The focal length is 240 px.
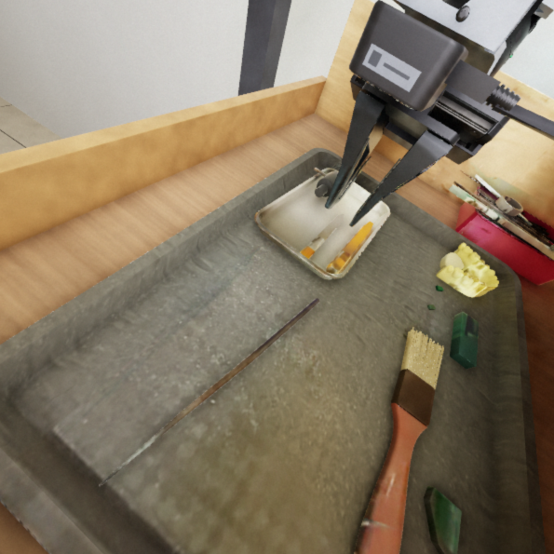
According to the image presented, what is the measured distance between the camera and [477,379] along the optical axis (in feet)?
0.63

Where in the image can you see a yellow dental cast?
[477, 275]

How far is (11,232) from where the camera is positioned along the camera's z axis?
15.0 cm

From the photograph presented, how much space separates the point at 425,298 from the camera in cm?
22.8

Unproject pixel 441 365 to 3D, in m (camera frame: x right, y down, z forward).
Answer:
(0.134, 0.073, 0.189)

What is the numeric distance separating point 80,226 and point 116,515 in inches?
6.91

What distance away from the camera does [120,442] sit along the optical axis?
113 millimetres

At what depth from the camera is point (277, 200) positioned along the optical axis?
0.23 meters

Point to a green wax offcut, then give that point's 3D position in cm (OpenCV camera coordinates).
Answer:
[449,516], at (9.7, 13.5, 12.7)

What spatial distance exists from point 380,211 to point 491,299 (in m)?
0.15

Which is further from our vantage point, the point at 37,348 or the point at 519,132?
the point at 519,132

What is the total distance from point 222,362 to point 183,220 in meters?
0.13

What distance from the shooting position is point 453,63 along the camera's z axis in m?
0.10

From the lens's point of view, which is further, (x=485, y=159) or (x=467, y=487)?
(x=485, y=159)

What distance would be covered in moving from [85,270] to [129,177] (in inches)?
3.37

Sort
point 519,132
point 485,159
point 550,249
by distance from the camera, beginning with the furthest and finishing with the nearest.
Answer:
point 485,159, point 519,132, point 550,249

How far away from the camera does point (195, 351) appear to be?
0.476ft

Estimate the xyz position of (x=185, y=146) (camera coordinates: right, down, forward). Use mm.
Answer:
(-85, -121, 224)

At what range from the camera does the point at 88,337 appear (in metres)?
0.13

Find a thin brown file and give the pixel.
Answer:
(292,322)
